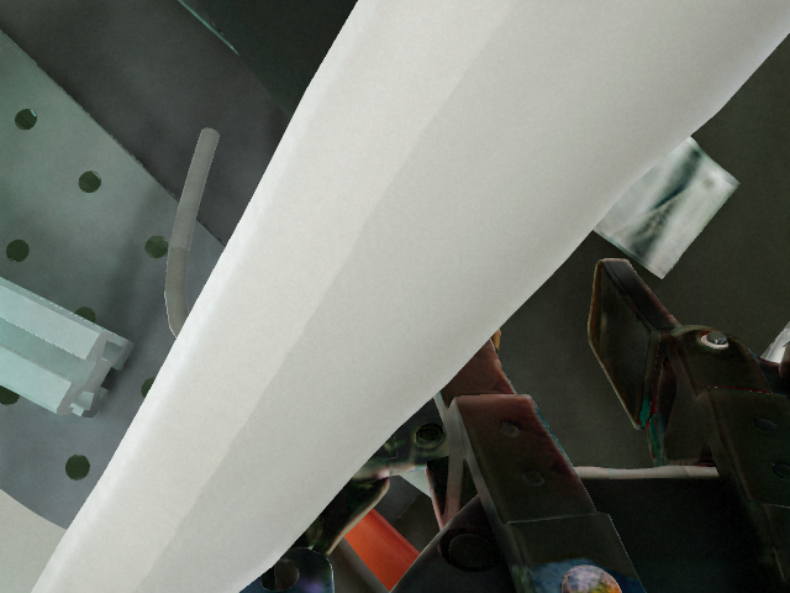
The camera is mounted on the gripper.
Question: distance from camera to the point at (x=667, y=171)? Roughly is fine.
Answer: Around 20 cm

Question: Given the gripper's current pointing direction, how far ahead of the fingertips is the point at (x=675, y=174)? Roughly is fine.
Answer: Around 4 cm

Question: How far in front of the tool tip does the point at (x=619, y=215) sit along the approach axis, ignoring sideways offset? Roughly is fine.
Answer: Around 3 cm

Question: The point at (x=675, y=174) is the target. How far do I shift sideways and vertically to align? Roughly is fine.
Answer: Right by 4 cm, up by 2 cm

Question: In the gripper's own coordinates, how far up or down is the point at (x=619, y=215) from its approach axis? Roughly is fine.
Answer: Up by 1 cm

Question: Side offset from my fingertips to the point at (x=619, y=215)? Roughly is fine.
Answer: Right by 3 cm

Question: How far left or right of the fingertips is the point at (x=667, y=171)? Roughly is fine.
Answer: Right by 4 cm

